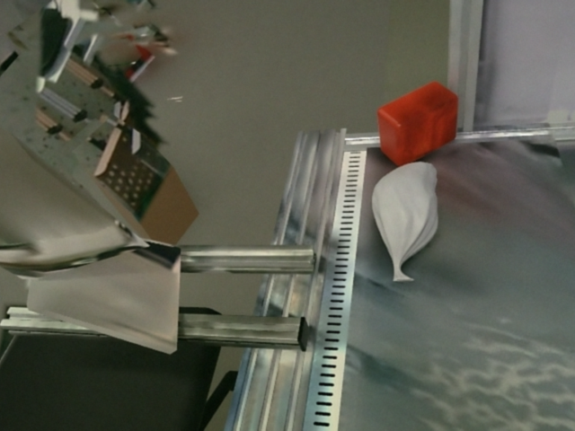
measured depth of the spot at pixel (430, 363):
524 mm.
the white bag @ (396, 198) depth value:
616 mm.
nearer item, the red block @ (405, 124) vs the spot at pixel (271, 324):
The spot at pixel (271, 324).
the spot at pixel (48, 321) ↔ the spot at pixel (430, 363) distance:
503 mm.
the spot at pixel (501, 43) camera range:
666 mm.
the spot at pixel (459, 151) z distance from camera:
730 mm.
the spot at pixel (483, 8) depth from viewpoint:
634 mm.
